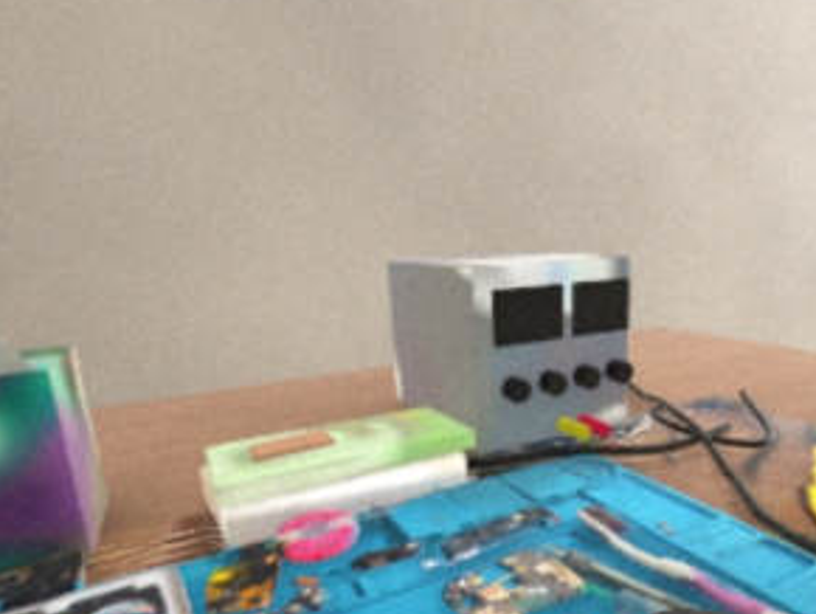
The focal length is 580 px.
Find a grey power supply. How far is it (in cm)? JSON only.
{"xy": [530, 356], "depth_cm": 47.2}
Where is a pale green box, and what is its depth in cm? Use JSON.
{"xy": [398, 437], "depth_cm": 40.8}
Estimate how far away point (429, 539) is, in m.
0.338
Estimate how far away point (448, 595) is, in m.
0.277
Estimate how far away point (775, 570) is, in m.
0.295
